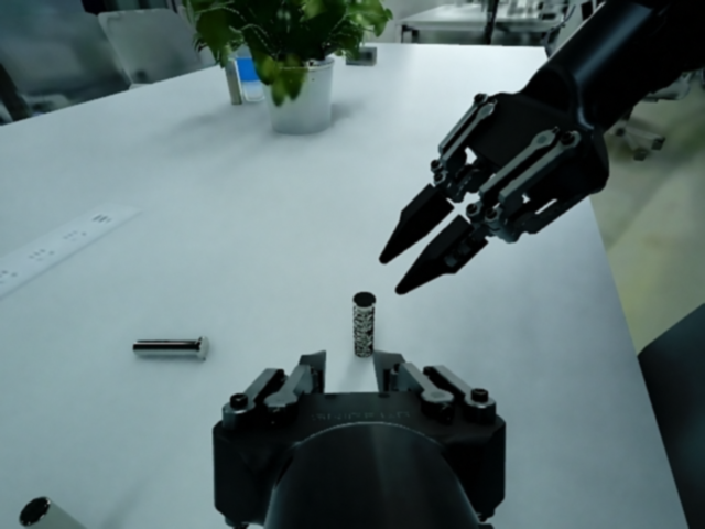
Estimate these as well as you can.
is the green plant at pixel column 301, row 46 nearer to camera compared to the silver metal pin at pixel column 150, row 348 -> Nope
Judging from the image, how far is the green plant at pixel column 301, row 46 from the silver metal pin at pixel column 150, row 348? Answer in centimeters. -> Close to 58.7 cm.
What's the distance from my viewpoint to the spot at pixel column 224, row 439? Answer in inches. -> I'd say 4.2 in.
